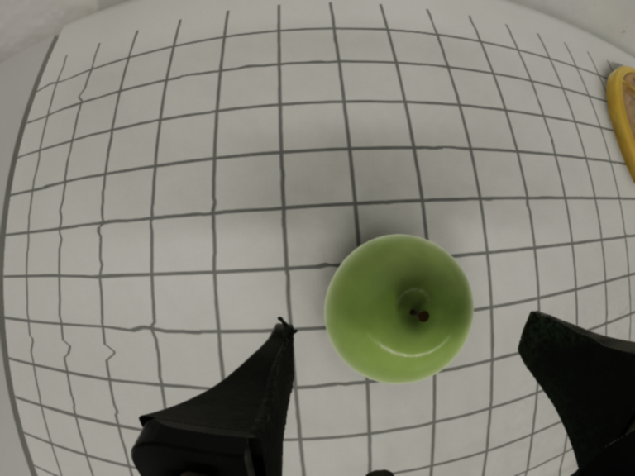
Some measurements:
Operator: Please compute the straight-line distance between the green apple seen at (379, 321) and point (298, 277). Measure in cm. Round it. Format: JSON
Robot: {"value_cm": 8}
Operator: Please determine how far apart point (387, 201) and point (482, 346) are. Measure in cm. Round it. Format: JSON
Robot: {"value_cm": 13}
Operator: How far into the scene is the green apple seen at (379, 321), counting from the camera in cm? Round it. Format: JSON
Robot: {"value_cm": 12}
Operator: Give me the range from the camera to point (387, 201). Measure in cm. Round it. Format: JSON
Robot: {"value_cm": 21}
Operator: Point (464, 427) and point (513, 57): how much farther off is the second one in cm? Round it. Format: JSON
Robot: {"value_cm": 5}
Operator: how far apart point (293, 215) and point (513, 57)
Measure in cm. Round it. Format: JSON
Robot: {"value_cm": 27}
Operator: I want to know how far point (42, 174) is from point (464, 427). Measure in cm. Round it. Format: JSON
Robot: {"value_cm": 41}
